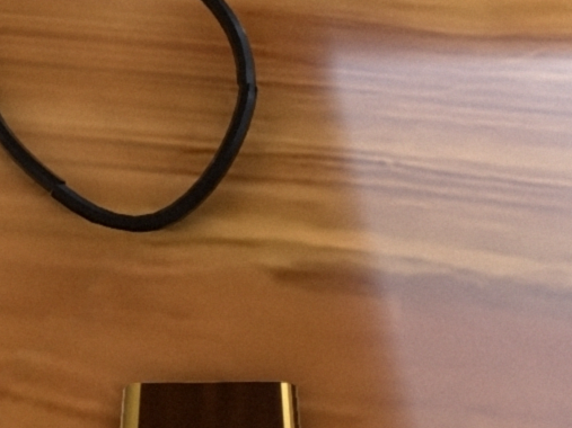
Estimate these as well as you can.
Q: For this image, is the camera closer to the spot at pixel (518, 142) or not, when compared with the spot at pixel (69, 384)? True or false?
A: false
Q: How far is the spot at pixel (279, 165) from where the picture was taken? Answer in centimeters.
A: 14.2
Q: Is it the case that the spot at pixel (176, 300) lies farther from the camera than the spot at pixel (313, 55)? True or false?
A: false
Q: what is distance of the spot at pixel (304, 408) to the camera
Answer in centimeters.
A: 11.0
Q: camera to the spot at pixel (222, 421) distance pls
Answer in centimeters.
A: 9.0
